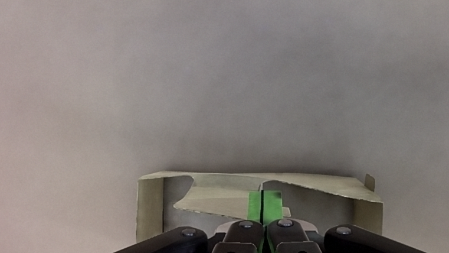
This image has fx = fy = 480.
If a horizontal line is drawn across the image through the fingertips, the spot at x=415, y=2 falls above it.
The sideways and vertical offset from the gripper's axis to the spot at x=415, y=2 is 123 mm to the right and 98 mm up.
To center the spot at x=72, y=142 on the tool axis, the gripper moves 168 mm to the left and 20 mm down.
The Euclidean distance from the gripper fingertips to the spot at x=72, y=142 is 275 mm.
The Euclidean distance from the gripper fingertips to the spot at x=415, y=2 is 269 mm.
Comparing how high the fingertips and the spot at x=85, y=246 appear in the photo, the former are higher.
